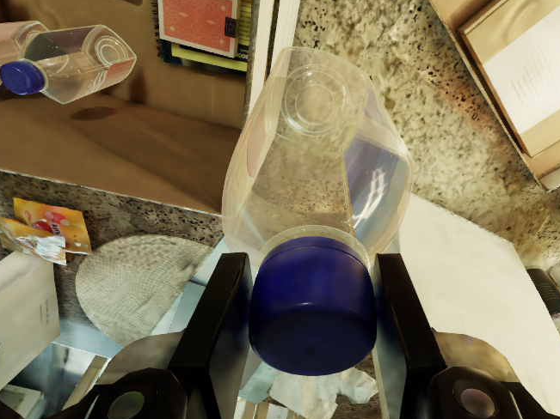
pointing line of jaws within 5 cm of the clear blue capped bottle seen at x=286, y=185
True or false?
true
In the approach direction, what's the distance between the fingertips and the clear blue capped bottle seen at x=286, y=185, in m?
0.011 m along the approach axis.
